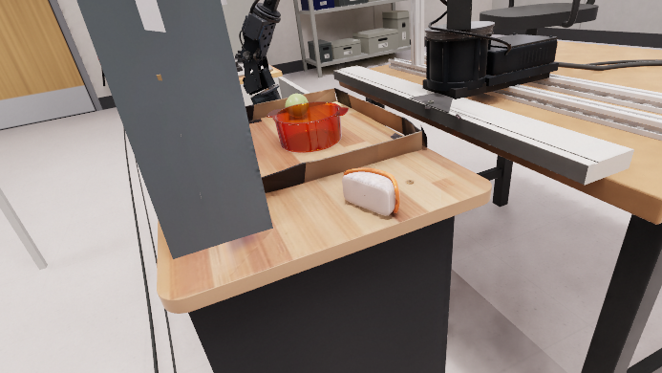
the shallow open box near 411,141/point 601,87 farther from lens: Point 601,87.
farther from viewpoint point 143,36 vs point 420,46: Point 420,46.
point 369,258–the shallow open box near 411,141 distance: 0.139 m.
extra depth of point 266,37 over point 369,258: 0.281 m.
